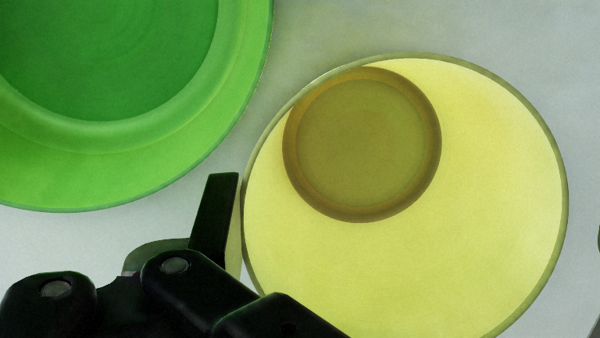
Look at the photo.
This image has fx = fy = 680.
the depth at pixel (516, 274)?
6.8 inches.
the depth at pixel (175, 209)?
9.5 inches.
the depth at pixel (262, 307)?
3.8 inches.
